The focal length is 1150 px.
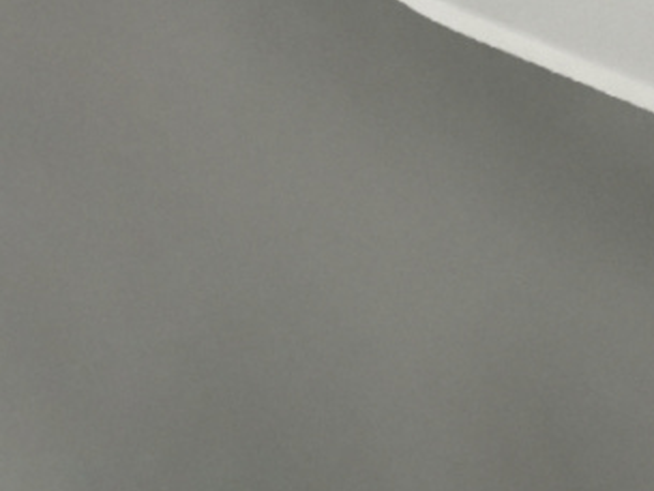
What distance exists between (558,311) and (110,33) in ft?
0.43

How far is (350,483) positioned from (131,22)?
5.40 inches

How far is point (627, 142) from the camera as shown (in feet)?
0.77

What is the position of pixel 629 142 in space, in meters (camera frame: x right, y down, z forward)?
(0.063, -0.021, 0.234)

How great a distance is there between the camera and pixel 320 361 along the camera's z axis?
1.008ft

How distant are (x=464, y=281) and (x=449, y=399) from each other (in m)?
0.04

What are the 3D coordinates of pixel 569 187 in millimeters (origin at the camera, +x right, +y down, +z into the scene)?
(53, -13, 246)

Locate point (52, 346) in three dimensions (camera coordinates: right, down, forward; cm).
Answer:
(-8.3, 3.1, 36.2)

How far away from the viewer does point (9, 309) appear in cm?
36.4

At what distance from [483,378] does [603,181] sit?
0.214 feet

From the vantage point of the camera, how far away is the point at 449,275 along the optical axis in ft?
0.90

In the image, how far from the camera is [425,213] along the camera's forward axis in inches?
10.57

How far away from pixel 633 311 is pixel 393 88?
74 mm

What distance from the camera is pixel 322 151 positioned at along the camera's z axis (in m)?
0.28

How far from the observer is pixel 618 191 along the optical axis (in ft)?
0.79

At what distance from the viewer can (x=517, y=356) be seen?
10.76 inches

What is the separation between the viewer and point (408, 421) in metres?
0.30
